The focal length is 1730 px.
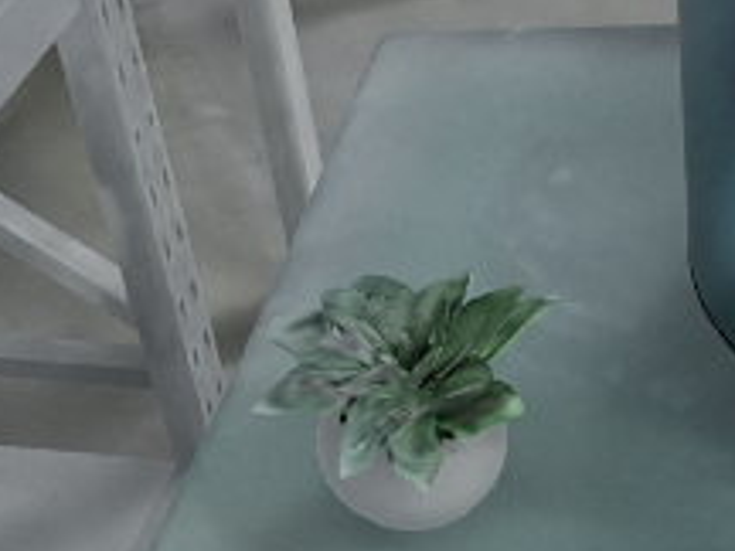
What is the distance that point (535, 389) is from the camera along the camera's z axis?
2.197 feet

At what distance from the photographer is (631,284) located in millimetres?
713

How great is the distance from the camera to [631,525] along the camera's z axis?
1.983 feet

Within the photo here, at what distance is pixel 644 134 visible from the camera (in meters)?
0.80

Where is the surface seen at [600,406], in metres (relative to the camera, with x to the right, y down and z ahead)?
(0.088, 0.049, 0.656)

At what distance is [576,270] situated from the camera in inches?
28.58

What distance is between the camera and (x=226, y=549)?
24.62 inches

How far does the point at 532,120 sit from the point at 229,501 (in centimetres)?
27.3

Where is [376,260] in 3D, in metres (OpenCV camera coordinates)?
(0.004, -0.007, 0.754)

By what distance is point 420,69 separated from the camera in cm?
88.1

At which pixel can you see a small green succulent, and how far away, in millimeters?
[444, 440], 591 millimeters

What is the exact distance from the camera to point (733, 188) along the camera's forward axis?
22.91 inches
